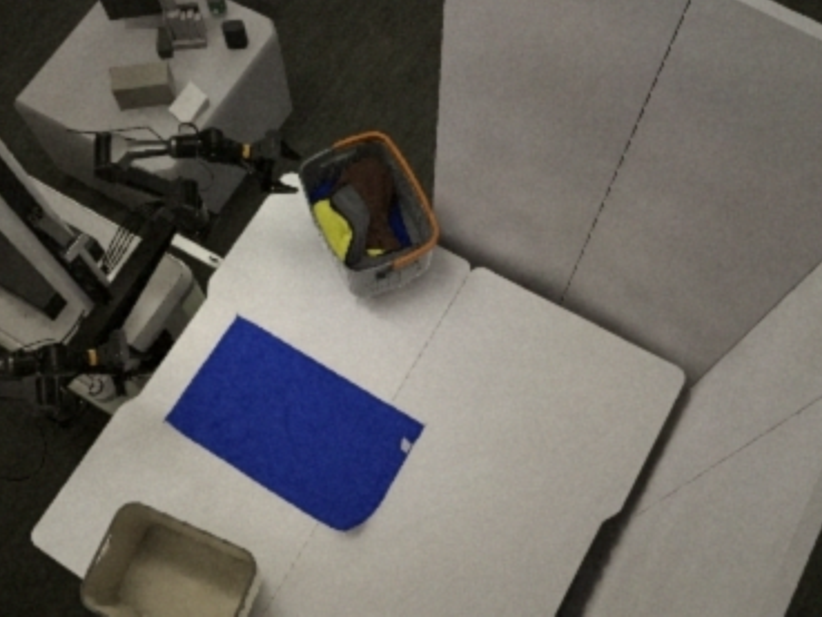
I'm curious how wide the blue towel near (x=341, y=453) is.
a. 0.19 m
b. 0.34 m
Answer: b. 0.34 m
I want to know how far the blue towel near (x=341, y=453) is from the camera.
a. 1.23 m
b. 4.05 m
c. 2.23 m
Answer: c. 2.23 m
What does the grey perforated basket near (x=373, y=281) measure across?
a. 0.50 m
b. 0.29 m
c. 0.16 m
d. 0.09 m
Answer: b. 0.29 m
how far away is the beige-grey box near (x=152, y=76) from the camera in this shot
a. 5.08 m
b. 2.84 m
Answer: b. 2.84 m
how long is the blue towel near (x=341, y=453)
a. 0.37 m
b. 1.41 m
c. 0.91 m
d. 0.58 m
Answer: d. 0.58 m
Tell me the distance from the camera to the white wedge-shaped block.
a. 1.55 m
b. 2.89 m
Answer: b. 2.89 m
